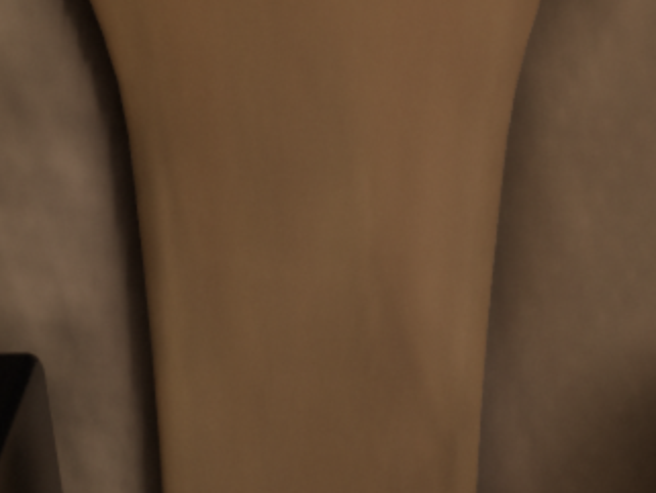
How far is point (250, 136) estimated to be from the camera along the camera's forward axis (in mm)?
101

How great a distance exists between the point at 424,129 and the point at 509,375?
2.2 centimetres

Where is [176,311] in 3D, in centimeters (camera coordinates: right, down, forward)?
(-0.9, 0.4, 10.7)

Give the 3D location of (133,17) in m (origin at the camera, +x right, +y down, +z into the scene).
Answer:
(-0.011, -0.013, 0.098)

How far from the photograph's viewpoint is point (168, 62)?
0.099 m

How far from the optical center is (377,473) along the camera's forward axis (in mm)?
112

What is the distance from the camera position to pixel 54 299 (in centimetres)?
11.4

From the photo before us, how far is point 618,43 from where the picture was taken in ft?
0.338

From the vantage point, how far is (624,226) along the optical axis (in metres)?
0.109

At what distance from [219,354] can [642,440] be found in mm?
30

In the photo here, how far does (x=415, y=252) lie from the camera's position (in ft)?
0.341

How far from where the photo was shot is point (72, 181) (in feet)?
0.360

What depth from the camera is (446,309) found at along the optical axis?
10.6 cm

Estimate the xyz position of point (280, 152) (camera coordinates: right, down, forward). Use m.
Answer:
(-0.003, -0.005, 0.101)
